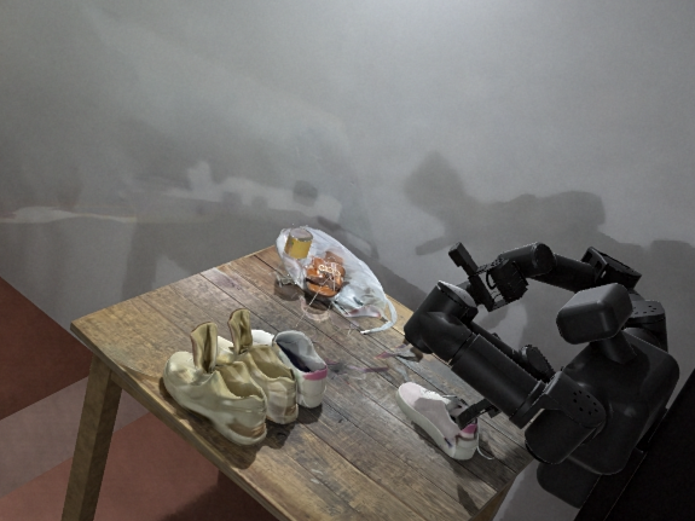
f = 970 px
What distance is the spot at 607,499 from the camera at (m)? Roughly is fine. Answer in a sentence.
I'd estimate 1.9 metres.
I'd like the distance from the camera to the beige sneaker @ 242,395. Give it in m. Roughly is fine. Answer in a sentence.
It's about 2.1 metres away.
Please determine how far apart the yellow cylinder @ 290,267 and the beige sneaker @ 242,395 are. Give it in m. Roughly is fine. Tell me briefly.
Straight line: 0.5 metres.
